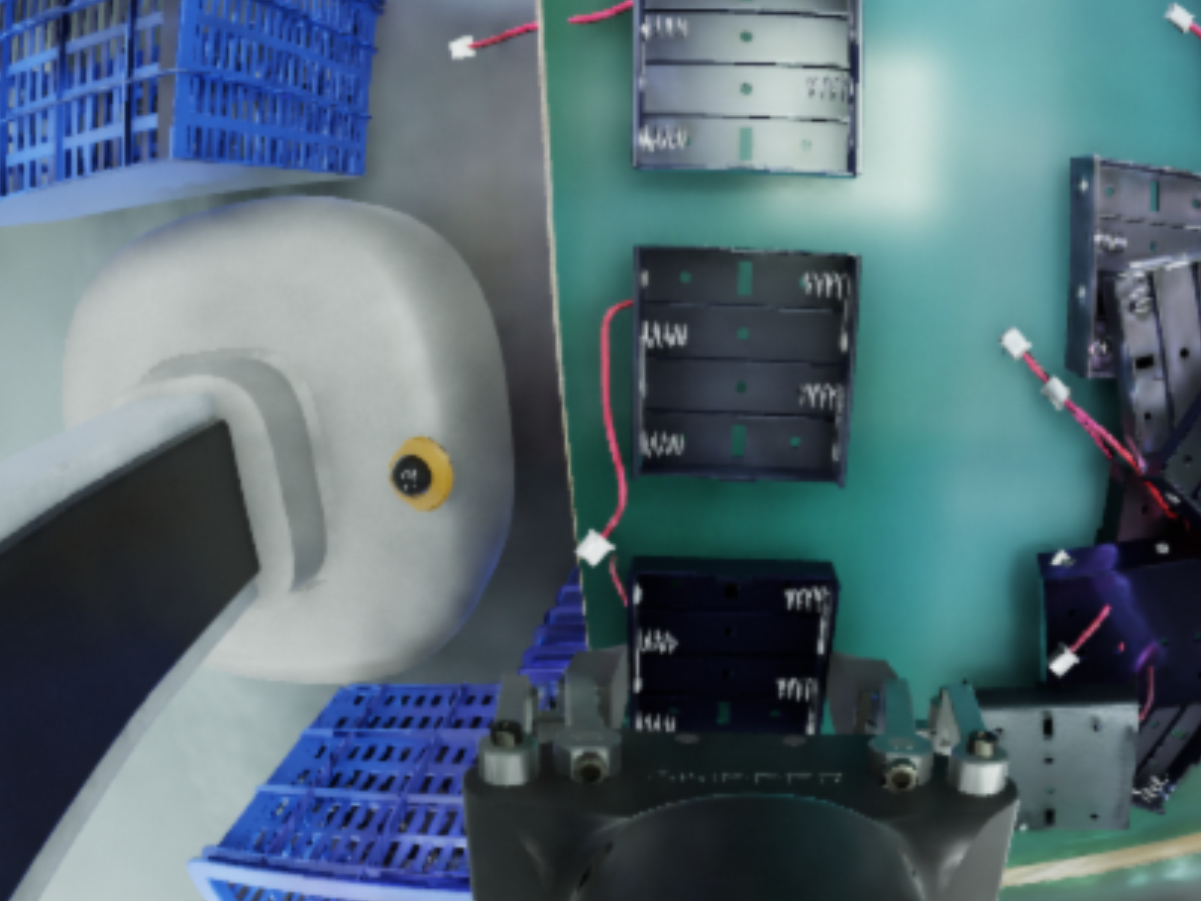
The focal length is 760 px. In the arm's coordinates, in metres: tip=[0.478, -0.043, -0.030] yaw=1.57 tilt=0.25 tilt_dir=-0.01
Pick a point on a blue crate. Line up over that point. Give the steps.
Blue crate: pixel (292, 875)
Where the gripper would land: (727, 641)
Offset right in the image ≈ -0.304 m
Offset up in the image ≈ -0.302 m
Image right, in the arm's axes = (cos(yaw), sin(yaw)) = (cos(1.57), sin(1.57)) = (0.001, 1.000)
Image up, in the arm's axes = (-sin(yaw), cos(yaw)) = (-1.000, 0.001)
Move = offset right × image right + offset up × image up = -0.304 × (0.001, 1.000) + (-0.302) × (-1.000, 0.001) = (0.302, -0.304) m
Goal = tip + move = (0.478, -0.043) + (0.302, -0.304) = (0.780, -0.347) m
Distance to move = √(0.302² + (-0.304)²) = 0.429 m
Lined up before the move (within 0.02 m)? 0.429 ≥ 0.02, so no
